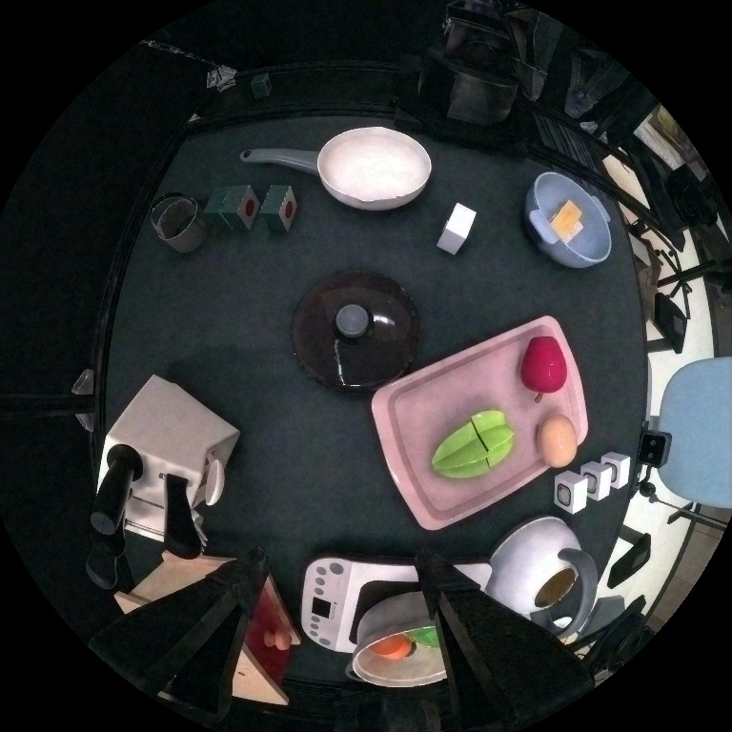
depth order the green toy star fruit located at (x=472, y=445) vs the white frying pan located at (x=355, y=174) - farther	white frying pan
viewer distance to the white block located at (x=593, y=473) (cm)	21.3
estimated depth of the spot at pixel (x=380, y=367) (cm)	22.0
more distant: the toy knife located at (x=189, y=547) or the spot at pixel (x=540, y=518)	spot at pixel (x=540, y=518)
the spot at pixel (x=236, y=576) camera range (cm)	6.6
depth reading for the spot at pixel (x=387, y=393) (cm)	22.5
